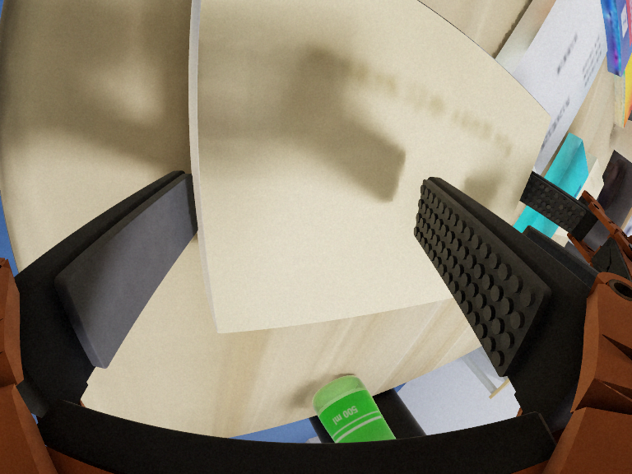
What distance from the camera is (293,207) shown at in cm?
9.6

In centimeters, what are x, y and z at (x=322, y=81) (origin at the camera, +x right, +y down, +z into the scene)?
(0.2, -4.1, 7.6)

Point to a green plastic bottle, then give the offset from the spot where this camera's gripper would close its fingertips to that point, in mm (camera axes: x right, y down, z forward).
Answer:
[341, 410], offset (31, 196, 183)

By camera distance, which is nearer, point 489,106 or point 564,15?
point 489,106

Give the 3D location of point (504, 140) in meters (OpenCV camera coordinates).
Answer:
(0.089, -0.046, 0.126)

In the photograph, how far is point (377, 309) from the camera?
0.156m

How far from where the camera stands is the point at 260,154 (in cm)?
8.1

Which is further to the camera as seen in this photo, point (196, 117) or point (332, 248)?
point (332, 248)

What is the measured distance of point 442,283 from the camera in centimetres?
17.5

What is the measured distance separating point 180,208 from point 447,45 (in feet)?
0.326

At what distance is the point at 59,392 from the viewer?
0.113 feet

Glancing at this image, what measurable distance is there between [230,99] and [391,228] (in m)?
0.080

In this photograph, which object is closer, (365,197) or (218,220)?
(218,220)

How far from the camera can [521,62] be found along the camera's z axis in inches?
6.03

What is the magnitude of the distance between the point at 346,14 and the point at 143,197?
7.0 cm

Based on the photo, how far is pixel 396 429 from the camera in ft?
1.280

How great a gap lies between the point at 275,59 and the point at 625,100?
1.882ft

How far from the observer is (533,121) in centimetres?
12.9
